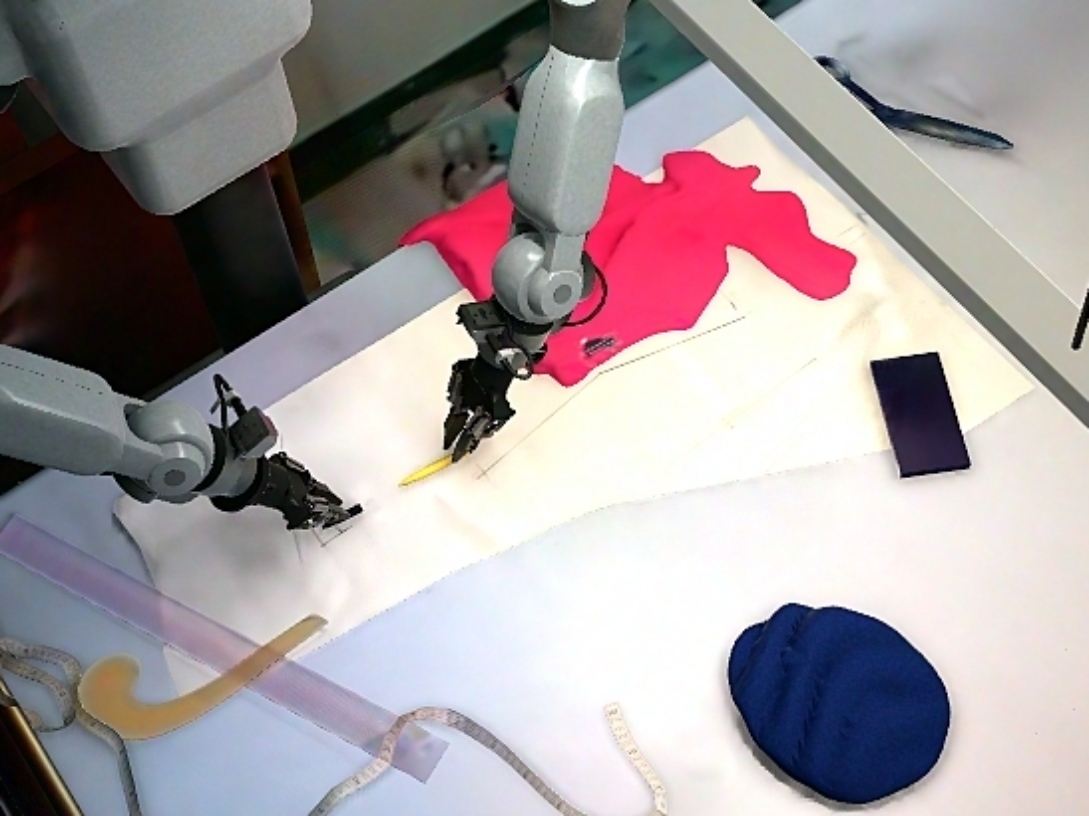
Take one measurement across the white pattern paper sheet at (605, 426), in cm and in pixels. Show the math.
Actual size: about 90.4 cm
Edges: (255, 640), (889, 253)
Size in pixels = sqrt((889 - 255)^2 + (640 - 253)^2) = 743 px
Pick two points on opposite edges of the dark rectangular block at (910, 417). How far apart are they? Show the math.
Actual size: about 8.1 cm
Edges: (886, 424), (953, 405)
Size in pixels = sqrt((953 - 886)^2 + (424 - 405)^2) = 70 px
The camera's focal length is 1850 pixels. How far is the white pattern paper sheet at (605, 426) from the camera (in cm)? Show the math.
Depth = focal length * actual size / size in pixels = 1850 * 90.4 / 743 = 225.1 cm
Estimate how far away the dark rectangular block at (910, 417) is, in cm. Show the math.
Depth = focal length * actual size / size in pixels = 1850 * 8.1 / 70 = 214.1 cm
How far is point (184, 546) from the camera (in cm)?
218.4
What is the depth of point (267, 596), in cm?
213.8
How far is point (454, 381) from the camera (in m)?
2.13
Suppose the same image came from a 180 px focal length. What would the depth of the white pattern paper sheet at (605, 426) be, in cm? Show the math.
Depth = focal length * actual size / size in pixels = 180 * 90.4 / 743 = 21.9 cm
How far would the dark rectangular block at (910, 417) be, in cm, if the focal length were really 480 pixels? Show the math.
Depth = focal length * actual size / size in pixels = 480 * 8.1 / 70 = 55.5 cm
